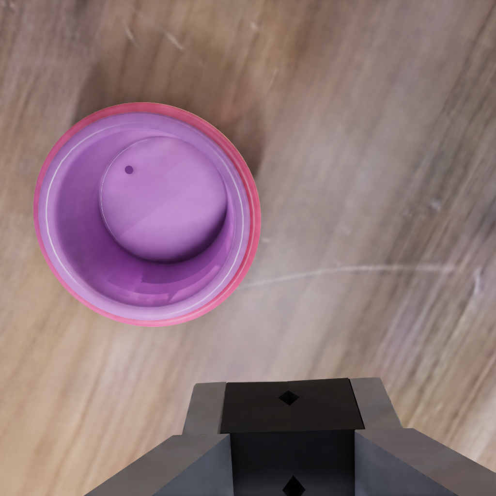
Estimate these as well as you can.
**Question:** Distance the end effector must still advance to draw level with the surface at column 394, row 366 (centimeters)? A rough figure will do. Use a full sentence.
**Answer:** Moving straight along its axis, the tool tip reaches the level of the surface at column 394, row 366 after 13cm.

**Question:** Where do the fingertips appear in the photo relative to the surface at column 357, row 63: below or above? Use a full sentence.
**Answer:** In the photo, the fingertips are below the surface at column 357, row 63.

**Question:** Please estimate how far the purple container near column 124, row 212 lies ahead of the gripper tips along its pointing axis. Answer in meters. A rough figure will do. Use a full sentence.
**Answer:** The approach-axis offset between the TCP and the purple container near column 124, row 212 is 0.11m.

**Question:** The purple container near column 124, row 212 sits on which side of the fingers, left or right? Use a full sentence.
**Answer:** Relative to the gripper, the purple container near column 124, row 212 is on the left.

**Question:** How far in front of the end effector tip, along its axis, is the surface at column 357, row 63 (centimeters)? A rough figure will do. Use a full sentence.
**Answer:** Measured along the approach axis, the fingertips are short of the surface at column 357, row 63 by 12cm.

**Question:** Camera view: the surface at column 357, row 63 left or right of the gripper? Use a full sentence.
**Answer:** Compared with the jaws, the surface at column 357, row 63 is off to the right.

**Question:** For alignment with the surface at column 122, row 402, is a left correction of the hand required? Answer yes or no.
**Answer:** Yes.

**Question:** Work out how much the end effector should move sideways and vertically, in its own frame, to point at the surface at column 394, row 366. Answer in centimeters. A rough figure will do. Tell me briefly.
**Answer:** You'd move 5cm to the right and 5cm down.

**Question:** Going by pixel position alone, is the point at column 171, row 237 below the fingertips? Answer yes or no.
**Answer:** No.

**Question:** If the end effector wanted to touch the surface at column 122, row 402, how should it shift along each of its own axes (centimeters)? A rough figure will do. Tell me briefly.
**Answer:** Go 6cm to the left, 7cm down and 13cm forward.

